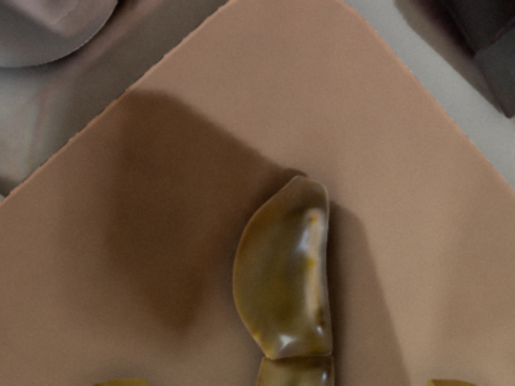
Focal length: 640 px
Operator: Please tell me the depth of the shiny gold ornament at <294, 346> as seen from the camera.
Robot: 3.9 inches
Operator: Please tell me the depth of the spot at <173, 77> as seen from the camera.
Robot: 4.0 inches
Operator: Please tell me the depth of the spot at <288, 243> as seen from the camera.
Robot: 3.8 inches
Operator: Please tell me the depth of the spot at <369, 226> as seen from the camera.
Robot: 4.1 inches
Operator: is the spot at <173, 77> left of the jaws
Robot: yes
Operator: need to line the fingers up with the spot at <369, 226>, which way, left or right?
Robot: right
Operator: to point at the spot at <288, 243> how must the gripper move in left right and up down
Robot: left by 0.0 inches and up by 0.8 inches
